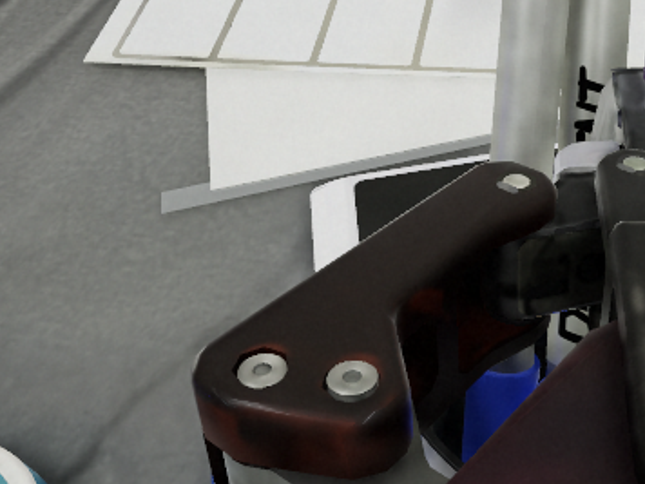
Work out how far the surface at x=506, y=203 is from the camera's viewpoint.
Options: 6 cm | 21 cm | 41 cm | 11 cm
11 cm
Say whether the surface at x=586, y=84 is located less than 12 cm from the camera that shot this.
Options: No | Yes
No
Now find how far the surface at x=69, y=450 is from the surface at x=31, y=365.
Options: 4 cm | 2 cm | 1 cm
4 cm
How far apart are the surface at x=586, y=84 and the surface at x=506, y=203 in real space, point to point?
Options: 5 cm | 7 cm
7 cm
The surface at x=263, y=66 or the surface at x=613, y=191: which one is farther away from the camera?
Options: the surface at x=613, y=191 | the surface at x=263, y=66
the surface at x=263, y=66
